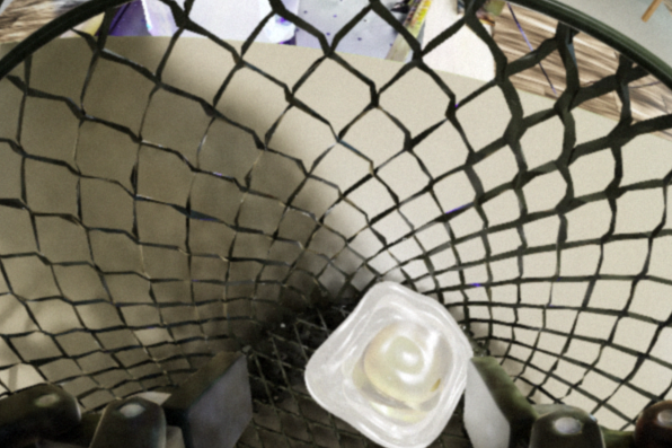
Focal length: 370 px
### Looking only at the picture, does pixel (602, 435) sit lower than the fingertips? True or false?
True

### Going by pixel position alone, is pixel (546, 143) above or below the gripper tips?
Above

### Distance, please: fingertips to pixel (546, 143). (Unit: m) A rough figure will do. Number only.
0.15

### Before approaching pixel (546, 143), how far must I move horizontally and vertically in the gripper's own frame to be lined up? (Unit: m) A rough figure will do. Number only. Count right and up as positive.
(0.09, 0.09)

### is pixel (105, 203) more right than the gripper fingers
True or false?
False

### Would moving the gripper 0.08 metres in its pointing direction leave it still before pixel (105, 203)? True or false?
False

